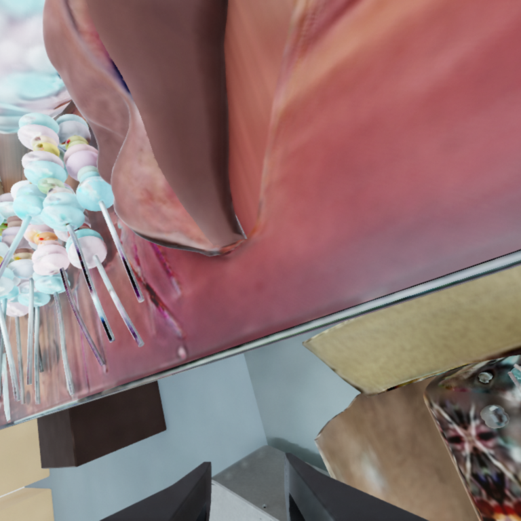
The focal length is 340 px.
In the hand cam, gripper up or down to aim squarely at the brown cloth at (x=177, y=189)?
up
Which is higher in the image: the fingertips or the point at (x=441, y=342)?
the point at (x=441, y=342)
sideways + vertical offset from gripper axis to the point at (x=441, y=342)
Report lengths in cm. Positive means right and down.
[21.1, 1.3]
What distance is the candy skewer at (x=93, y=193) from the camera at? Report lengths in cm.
23.3
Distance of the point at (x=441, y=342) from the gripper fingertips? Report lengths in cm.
32.1
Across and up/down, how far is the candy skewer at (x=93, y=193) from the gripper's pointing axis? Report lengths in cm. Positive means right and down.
[-10.7, -12.6]
